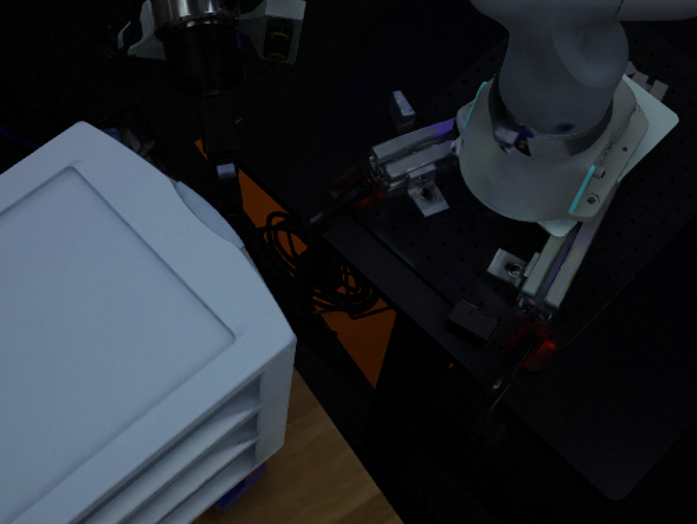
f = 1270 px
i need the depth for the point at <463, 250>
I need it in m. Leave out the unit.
1.39

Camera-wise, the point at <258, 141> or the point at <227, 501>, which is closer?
point at <227, 501>

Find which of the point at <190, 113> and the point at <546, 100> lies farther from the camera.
point at <190, 113>

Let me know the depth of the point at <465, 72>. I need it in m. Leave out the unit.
1.50

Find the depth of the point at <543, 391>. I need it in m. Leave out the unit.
1.33

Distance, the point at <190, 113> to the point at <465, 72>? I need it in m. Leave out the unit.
0.91

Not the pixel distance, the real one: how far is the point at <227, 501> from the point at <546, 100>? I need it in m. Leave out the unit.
0.48

